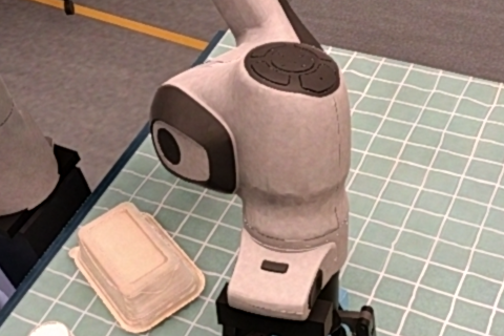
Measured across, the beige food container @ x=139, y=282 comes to 112 mm.
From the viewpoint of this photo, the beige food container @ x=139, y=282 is 874 mm away.
